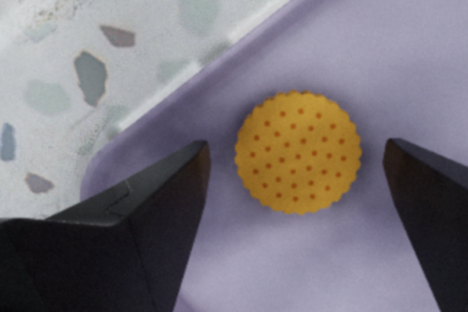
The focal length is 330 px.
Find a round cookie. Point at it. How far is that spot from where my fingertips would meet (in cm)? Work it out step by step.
Where the fingertips would meet: pixel (297, 154), depth ~ 11.1 cm
Round cookie: pixel (312, 140), depth ~ 11.8 cm
Forward = object depth - fingertip depth = 11.8 - 11.1 = 0.7 cm
Right of the fingertips ~ 0.6 cm
Down from the fingertips ~ -0.5 cm
Total distance = sqrt(forward**2 + right**2 + down**2) = sqrt(0.7**2 + 0.6**2 + (-0.5)**2) = 1.0 cm
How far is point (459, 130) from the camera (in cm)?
12.8
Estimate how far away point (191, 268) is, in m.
0.145
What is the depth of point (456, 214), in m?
0.073
